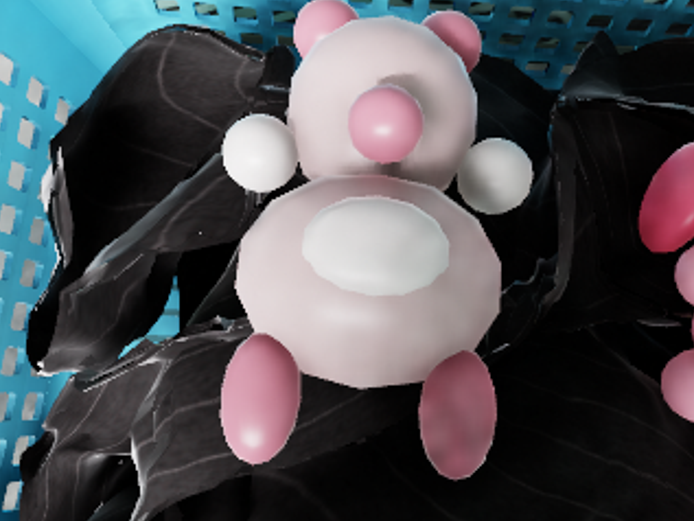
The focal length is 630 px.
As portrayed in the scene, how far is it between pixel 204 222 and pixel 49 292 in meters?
0.05

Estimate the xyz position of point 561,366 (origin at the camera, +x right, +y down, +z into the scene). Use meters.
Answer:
(0.044, 0.022, 0.127)

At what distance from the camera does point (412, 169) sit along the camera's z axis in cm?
10.0

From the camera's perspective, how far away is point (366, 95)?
0.09 metres

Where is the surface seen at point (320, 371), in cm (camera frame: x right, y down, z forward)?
(-0.4, 1.7, 9.5)

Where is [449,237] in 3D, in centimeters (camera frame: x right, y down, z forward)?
(1.5, -0.3, 9.2)

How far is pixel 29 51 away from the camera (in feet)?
0.60

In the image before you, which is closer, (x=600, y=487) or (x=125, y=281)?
(x=600, y=487)

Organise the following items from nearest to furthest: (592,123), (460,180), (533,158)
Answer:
(460,180), (592,123), (533,158)

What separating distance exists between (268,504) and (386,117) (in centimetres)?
7.9

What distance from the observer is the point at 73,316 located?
0.13 m

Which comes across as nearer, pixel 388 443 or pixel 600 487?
pixel 600 487

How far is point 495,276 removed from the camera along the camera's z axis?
0.10 meters

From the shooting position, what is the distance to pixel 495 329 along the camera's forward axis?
0.385 feet

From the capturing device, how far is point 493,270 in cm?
9.7

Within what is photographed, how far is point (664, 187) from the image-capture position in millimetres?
109

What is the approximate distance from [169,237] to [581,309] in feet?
0.28

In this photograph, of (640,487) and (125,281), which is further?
(125,281)

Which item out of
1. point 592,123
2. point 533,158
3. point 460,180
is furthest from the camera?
point 533,158

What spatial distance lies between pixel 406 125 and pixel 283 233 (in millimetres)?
24

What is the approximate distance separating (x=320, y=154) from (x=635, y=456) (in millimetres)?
76

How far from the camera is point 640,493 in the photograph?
111 mm

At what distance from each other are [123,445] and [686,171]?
0.439 ft
